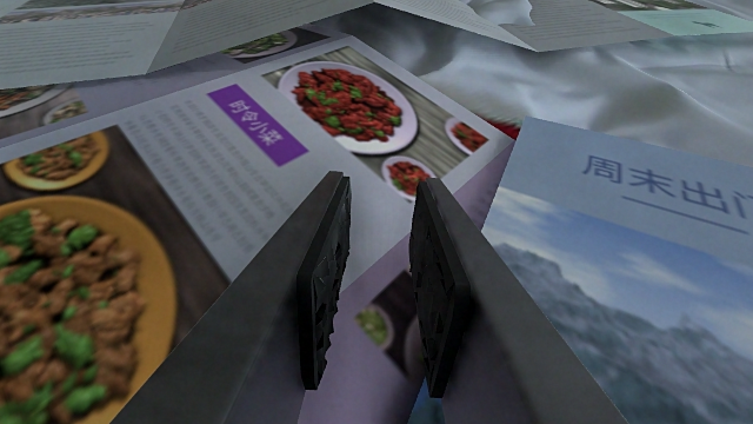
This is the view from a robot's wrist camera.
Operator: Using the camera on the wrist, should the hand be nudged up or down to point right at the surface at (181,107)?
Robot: up
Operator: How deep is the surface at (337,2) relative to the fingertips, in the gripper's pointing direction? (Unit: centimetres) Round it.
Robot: 11
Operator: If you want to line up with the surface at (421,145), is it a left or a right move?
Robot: right
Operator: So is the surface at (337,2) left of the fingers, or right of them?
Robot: left
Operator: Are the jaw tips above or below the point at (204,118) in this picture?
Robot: below
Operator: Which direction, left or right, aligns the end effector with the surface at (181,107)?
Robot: left
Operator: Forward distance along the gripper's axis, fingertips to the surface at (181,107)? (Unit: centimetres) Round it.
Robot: 6
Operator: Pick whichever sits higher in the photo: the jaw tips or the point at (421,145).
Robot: the point at (421,145)
